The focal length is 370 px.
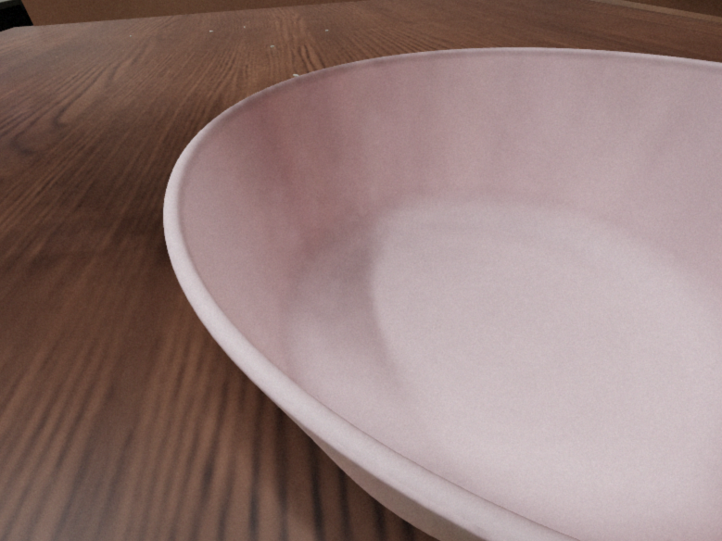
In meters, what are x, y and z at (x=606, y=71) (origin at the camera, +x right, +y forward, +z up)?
(0.061, 0.100, 0.050)

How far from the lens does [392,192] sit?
118 millimetres

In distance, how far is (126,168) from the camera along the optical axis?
6.46 inches

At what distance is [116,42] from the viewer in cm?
40.4

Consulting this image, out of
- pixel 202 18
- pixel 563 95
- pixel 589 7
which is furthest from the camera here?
pixel 202 18

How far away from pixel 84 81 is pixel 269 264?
31.9cm

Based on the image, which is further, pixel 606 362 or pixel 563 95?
pixel 563 95

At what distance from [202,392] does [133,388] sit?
0.02 m

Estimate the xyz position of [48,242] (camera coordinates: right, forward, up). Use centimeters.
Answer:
(-11.0, 12.1, 1.0)

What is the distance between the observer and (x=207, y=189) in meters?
0.06

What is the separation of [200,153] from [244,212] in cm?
1.5

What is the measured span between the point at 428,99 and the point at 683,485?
0.332 ft

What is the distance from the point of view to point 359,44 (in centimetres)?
35.3

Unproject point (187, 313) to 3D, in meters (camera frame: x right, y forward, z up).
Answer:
(-0.048, 0.097, -0.012)

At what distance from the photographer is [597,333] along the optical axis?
9.0 centimetres

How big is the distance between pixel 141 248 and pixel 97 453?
0.07 metres

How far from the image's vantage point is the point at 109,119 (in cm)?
21.3

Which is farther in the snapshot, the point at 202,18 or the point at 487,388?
the point at 202,18

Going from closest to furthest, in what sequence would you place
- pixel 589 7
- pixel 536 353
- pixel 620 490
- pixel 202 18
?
1. pixel 620 490
2. pixel 536 353
3. pixel 589 7
4. pixel 202 18

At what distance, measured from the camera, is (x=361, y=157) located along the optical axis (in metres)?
0.11

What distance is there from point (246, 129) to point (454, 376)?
2.67 inches

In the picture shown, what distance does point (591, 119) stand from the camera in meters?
0.10
